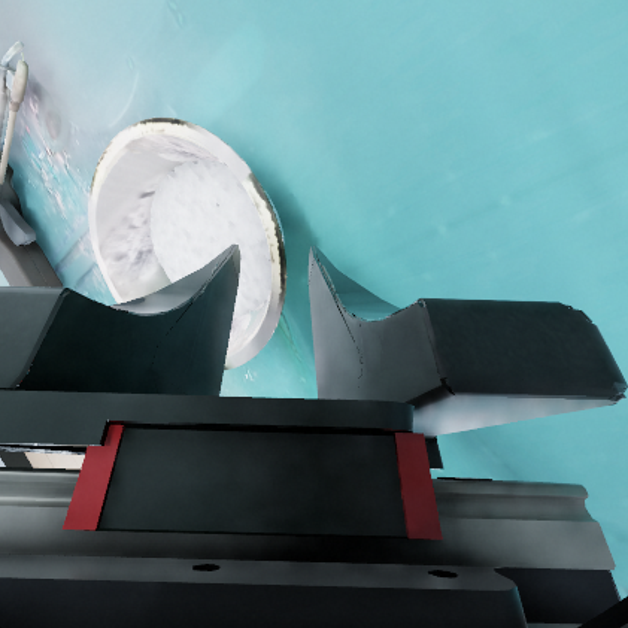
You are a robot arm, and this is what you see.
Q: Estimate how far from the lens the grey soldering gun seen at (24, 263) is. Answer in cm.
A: 25.3
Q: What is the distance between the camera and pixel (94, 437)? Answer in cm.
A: 3.0
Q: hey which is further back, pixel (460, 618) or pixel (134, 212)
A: pixel (134, 212)
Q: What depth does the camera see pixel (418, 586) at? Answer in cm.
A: 2.9
